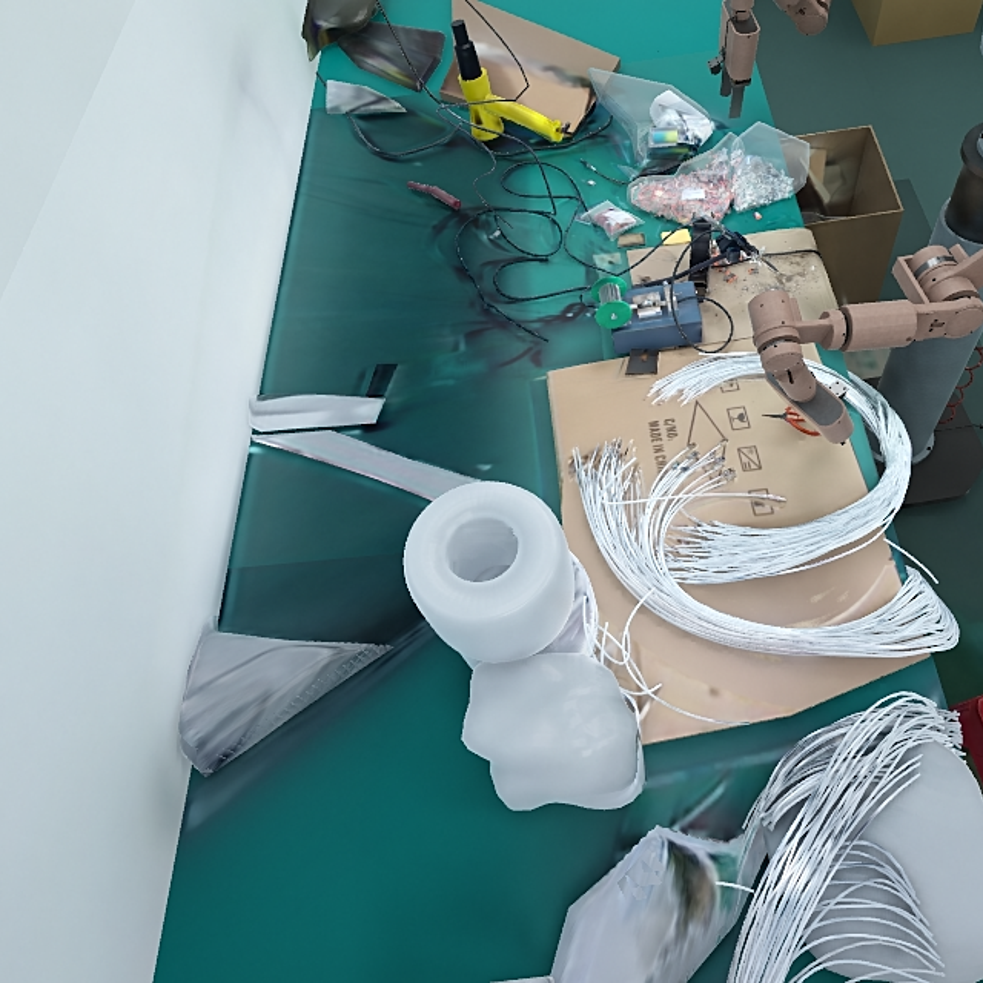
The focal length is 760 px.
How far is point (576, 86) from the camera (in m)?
2.033
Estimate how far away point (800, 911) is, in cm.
90.3
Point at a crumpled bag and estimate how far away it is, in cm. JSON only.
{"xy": [633, 933], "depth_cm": 97.0}
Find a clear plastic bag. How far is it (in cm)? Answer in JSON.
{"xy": [652, 103], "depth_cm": 190.8}
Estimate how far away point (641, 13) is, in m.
2.234
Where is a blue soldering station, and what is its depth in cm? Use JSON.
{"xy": [679, 311], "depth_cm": 150.3}
